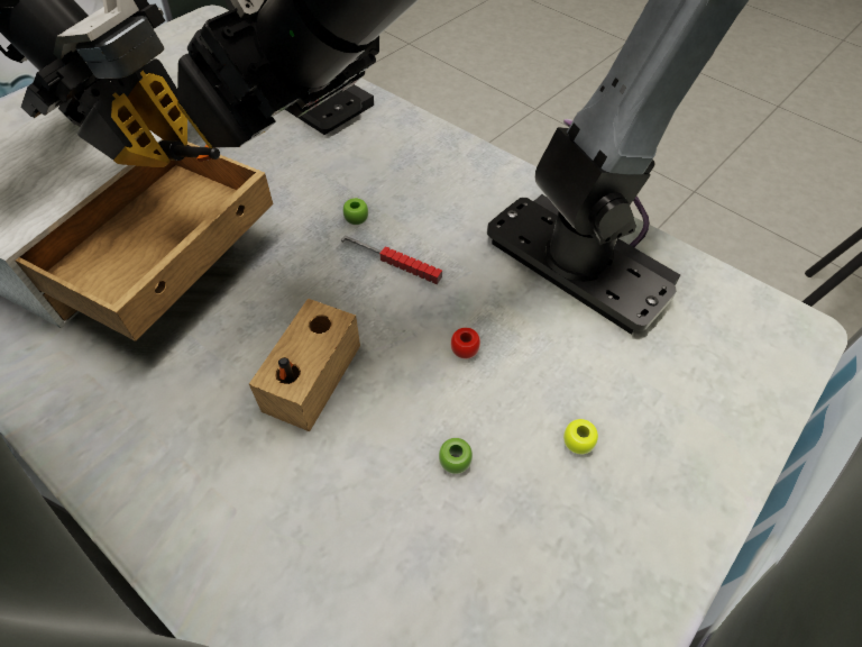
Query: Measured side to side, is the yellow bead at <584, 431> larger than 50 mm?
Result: Nope
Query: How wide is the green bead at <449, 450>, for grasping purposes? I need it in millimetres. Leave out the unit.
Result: 28
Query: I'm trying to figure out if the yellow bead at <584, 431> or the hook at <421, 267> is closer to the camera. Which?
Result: yellow bead
